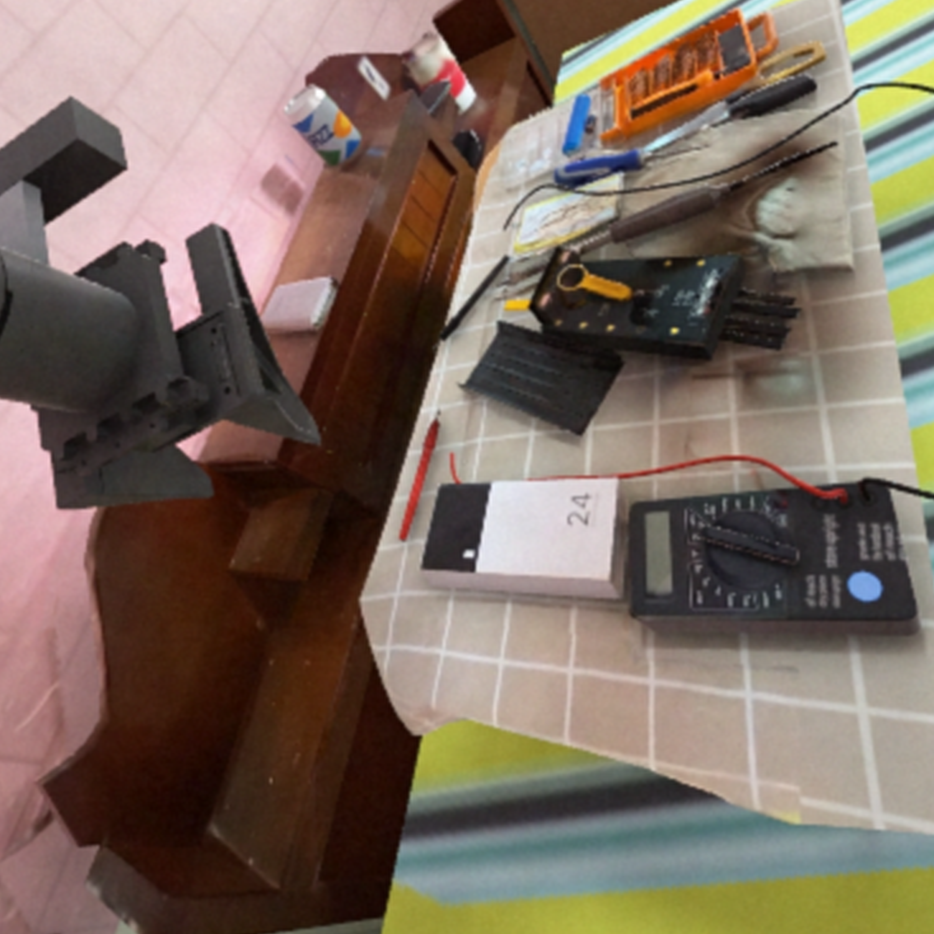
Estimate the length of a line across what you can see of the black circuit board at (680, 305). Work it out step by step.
Real size ≈ 17.8 cm
Opposite edges: (532, 299), (798, 311)
Size in pixels = √((798 − 532)² + (311 − 299)²) = 266 px
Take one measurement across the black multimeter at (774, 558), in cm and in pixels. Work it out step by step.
Real size ≈ 6.9 cm
Opposite edges: (774, 489), (774, 633)
Size in pixels = 633 − 489 = 144 px
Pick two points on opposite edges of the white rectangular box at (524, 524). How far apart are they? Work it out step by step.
Real size ≈ 6.8 cm
Opposite edges: (520, 592), (528, 481)
Size in pixels = √((528 − 520)² + (592 − 481)²) = 111 px
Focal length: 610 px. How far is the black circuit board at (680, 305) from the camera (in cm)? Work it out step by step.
Distance from the camera = focal length × real size ÷ size in pixels = 610 × 17.8 ÷ 266 = 40.8 cm
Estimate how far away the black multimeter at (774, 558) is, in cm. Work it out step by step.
Distance from the camera = focal length × real size ÷ size in pixels = 610 × 6.9 ÷ 144 = 29.2 cm
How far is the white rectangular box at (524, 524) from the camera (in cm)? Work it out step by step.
Distance from the camera = focal length × real size ÷ size in pixels = 610 × 6.8 ÷ 111 = 37.4 cm
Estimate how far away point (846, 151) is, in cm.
42.7
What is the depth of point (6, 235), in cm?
26.3
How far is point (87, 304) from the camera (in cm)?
24.5
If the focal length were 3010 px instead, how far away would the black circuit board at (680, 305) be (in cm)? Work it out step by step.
Distance from the camera = focal length × real size ÷ size in pixels = 3010 × 17.8 ÷ 266 = 201.4 cm
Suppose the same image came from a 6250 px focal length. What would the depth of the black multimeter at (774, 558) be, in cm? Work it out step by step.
Distance from the camera = focal length × real size ÷ size in pixels = 6250 × 6.9 ÷ 144 = 299.5 cm
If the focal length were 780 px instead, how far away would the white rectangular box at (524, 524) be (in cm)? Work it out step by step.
Distance from the camera = focal length × real size ÷ size in pixels = 780 × 6.8 ÷ 111 = 47.8 cm
